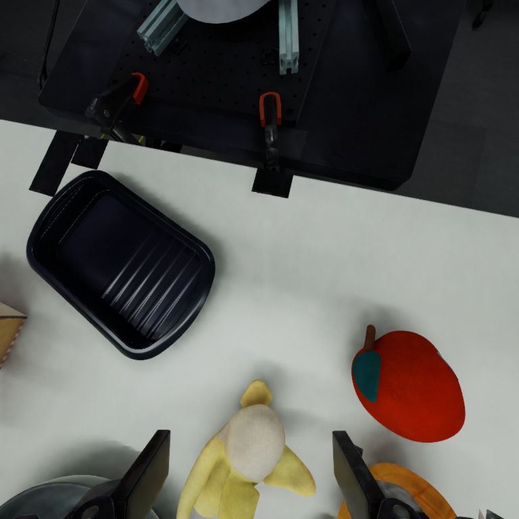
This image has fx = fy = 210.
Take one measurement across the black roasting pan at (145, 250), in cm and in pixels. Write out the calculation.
Physical size: about 15.2 cm
Edge pixels: (76, 309), (165, 215)
Size in pixels = sqrt((165 - 76)^2 + (309 - 215)^2) = 129 px
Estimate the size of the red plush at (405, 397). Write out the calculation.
Physical size: about 7.8 cm
Edge pixels: (391, 431), (429, 341)
Size in pixels = sqrt((429 - 391)^2 + (431 - 341)^2) = 98 px
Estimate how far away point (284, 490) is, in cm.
21.6
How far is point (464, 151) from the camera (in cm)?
100.7
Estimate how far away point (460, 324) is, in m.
0.221
